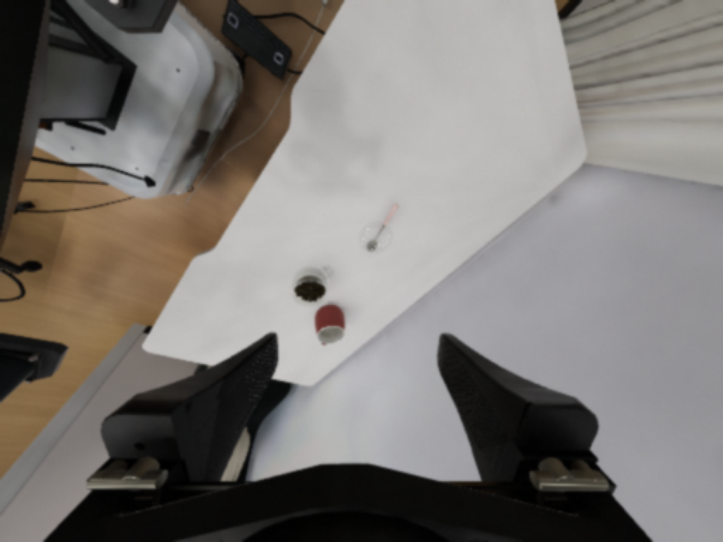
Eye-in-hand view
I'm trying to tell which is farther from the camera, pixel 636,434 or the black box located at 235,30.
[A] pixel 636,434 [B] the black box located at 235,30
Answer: [B]
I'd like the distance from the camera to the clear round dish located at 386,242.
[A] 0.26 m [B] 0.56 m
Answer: [B]
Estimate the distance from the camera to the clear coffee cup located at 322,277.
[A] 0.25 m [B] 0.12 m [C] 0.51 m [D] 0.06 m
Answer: [C]
